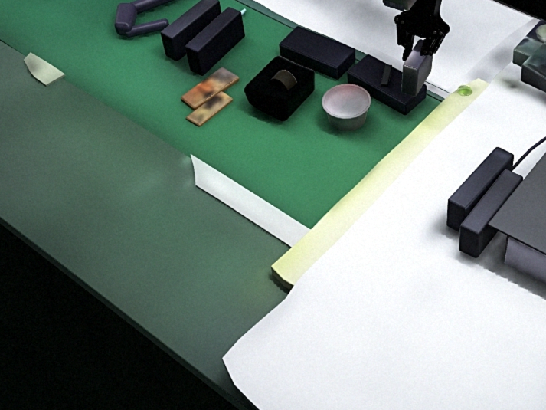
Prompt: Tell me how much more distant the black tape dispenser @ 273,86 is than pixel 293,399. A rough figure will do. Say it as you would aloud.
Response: Forty centimetres.

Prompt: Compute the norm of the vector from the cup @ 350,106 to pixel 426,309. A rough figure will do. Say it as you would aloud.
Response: Forty-four centimetres.

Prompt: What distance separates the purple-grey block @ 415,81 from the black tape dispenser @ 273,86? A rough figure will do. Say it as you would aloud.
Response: Twenty-six centimetres.

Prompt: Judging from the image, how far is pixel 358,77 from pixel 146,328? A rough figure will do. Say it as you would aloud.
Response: Sixty-one centimetres.

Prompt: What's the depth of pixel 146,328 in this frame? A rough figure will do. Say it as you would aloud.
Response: One hundred forty-five centimetres.

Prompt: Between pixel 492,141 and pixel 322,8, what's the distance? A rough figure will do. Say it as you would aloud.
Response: Fifty-one centimetres.

